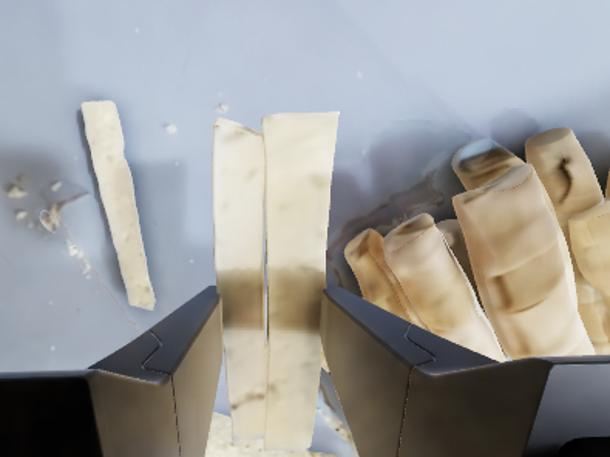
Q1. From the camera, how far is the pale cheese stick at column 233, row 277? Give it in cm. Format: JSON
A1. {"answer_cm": 9.3}

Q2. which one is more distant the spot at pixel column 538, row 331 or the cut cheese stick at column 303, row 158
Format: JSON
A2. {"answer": "spot at pixel column 538, row 331"}

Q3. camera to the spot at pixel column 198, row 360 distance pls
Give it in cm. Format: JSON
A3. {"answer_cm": 6.8}

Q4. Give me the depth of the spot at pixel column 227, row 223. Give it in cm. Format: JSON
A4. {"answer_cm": 8.8}

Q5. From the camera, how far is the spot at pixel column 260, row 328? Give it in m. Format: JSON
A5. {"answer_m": 0.100}

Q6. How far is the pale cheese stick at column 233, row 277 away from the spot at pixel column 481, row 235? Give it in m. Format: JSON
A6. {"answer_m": 0.118}

